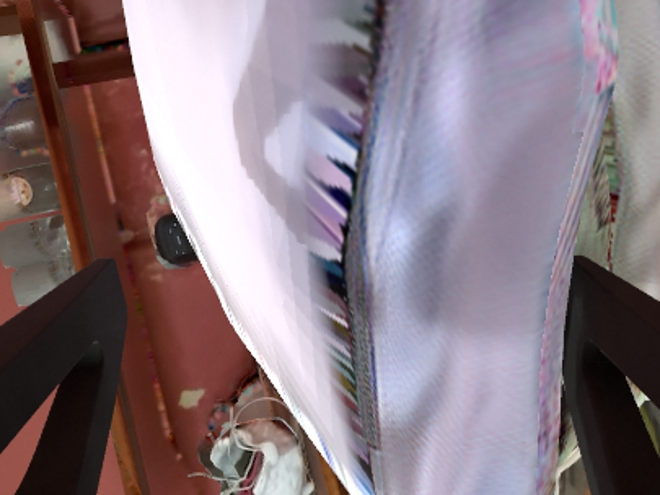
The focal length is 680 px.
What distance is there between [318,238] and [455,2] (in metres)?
0.053

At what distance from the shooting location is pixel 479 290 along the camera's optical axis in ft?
0.342

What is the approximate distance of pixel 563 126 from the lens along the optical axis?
8.9 cm

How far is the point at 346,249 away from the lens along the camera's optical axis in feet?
0.391

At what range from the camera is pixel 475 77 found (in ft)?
0.285

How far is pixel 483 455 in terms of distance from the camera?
118 mm

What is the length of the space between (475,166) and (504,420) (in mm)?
46

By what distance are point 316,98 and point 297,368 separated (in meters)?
0.081

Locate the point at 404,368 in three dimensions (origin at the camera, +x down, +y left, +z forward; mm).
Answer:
(21, -13, 119)

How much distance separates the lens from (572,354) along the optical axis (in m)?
0.115

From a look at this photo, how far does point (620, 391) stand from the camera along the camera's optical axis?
0.109m

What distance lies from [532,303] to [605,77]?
35 millimetres

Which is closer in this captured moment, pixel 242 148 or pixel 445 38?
pixel 445 38

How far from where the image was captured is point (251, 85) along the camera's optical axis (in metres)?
0.119

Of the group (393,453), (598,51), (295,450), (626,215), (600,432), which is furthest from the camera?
(295,450)

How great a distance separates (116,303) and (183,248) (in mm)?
1213

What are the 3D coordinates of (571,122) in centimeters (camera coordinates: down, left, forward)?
(-1.6, -3.1, 8.9)

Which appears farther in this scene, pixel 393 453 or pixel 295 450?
pixel 295 450

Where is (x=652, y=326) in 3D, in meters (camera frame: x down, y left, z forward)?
(0.010, -0.041, 0.090)

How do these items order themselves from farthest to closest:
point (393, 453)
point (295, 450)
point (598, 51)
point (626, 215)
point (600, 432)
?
point (295, 450)
point (626, 215)
point (393, 453)
point (600, 432)
point (598, 51)

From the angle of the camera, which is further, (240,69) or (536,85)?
(240,69)

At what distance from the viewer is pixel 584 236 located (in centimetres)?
17.9
